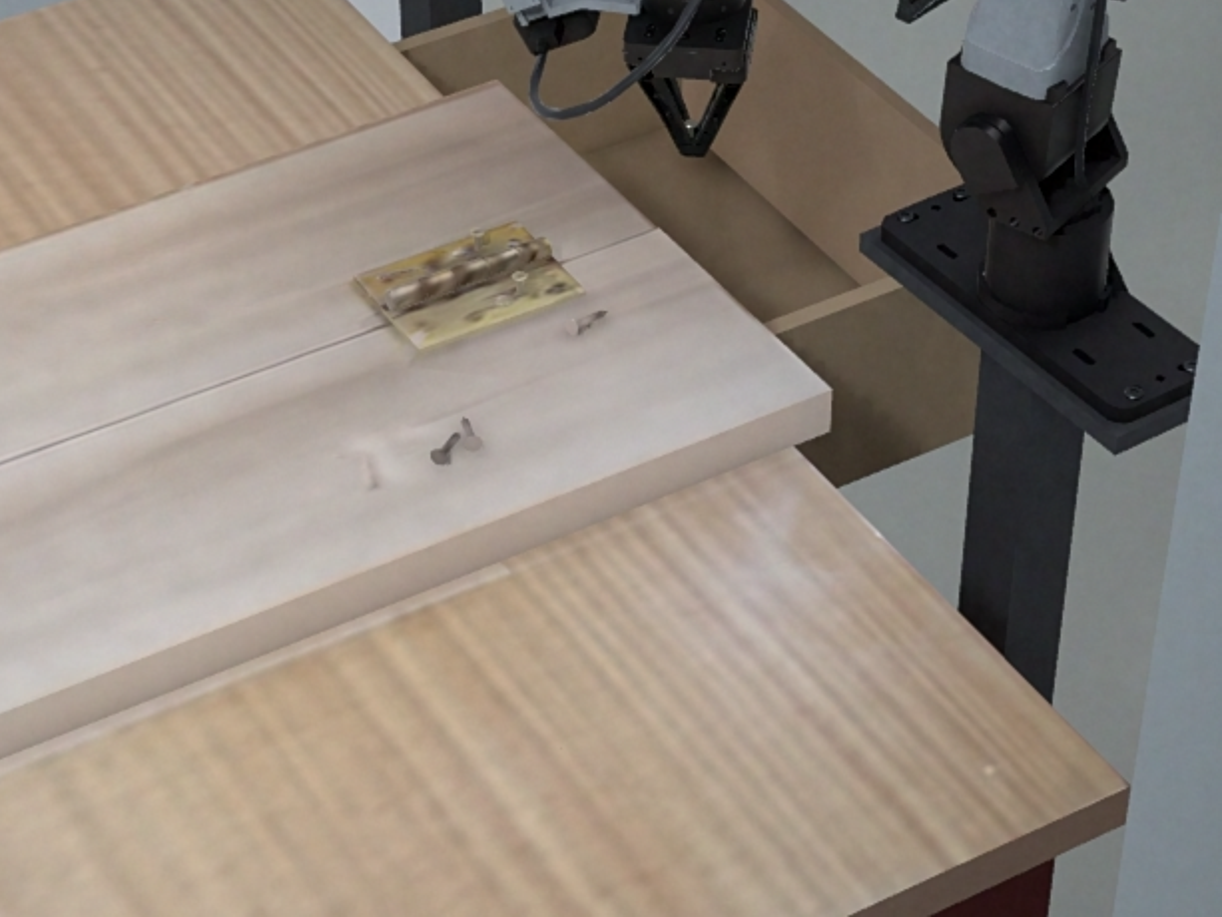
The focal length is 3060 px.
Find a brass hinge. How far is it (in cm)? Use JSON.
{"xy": [477, 284], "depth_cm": 163.2}
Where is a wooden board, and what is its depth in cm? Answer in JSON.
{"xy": [268, 268], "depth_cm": 165.6}
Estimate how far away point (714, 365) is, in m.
1.575
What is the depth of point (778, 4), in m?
1.950
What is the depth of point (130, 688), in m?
1.426
